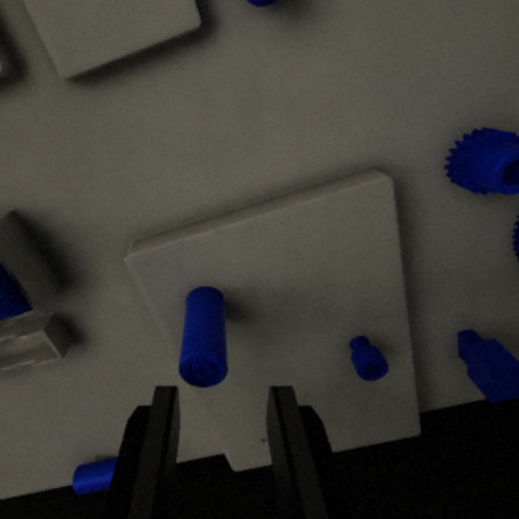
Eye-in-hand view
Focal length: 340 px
### Before I pick it up, is the blue cylinder at (210, 354) wider than 4 cm? Reply YES or NO.
NO

### how long the blue cylinder at (210, 354) in real life
I need it in cm.
The length of the blue cylinder at (210, 354) is about 3.8 cm.

### How far away from the viewer does the blue block at (487, 372) sit in cm?
In camera coordinates, the blue block at (487, 372) has a depth of 14.6 cm.

